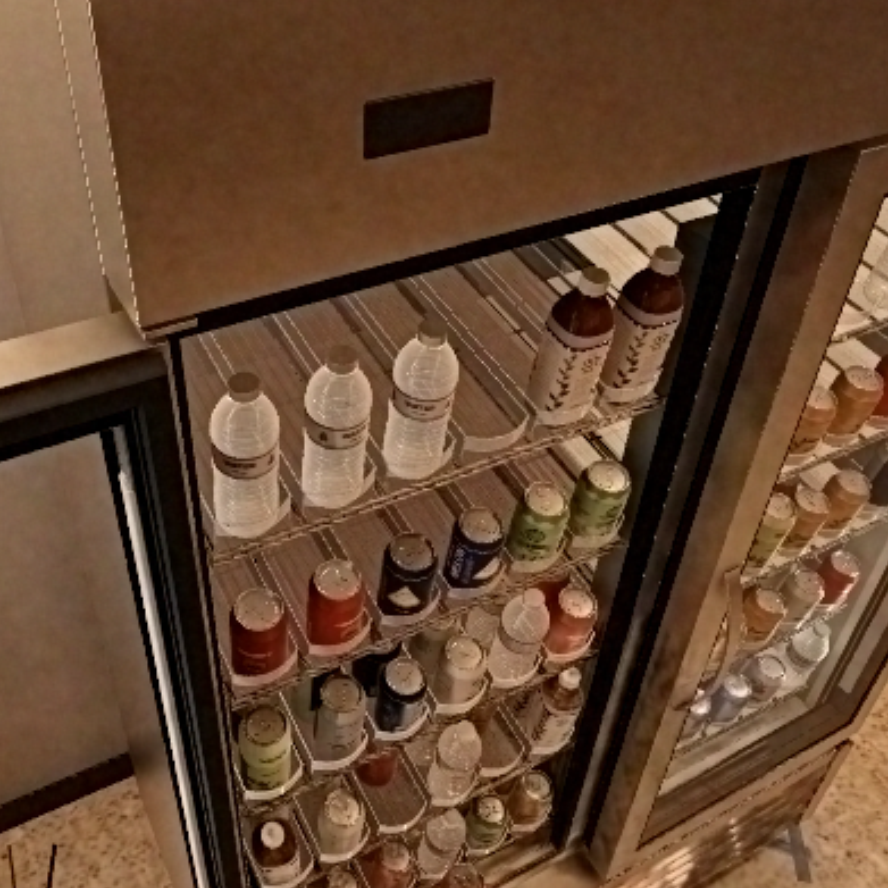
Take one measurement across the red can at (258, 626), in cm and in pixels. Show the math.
Real span ≈ 10.0 cm
Opposite edges: (258, 588), (258, 674)
Apparent span = 674 - 588 = 86 px
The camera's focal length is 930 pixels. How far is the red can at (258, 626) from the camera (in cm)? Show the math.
Depth = focal length · real span / apparent span = 930 · 10.0 / 86 = 108.1 cm
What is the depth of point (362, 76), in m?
0.581
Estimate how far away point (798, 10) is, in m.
0.722
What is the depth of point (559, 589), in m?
1.371
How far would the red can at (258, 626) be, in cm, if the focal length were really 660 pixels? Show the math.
Depth = focal length · real span / apparent span = 660 · 10.0 / 86 = 76.7 cm
